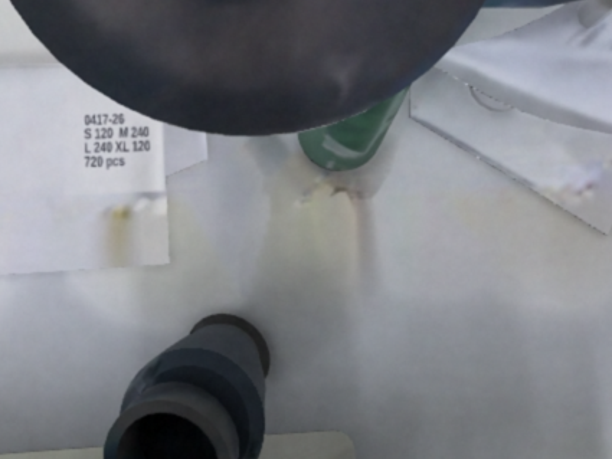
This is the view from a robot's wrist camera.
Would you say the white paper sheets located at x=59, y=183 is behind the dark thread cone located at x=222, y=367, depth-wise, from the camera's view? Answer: yep
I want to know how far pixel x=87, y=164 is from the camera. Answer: roughly 30.4 cm
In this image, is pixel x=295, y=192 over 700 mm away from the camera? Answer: nope
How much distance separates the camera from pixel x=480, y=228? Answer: roughly 33.6 cm
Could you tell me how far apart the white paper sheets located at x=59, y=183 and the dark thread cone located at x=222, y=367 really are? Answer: roughly 22.6 cm
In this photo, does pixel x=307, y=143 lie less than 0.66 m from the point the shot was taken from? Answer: yep
